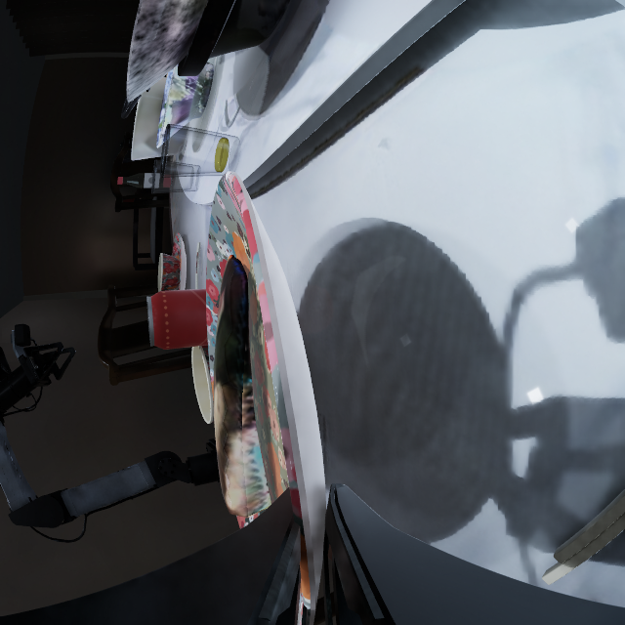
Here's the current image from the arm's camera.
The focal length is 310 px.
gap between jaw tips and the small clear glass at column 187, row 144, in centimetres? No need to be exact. ~29 cm
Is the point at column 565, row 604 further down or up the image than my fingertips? down
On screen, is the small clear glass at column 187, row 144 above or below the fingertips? above
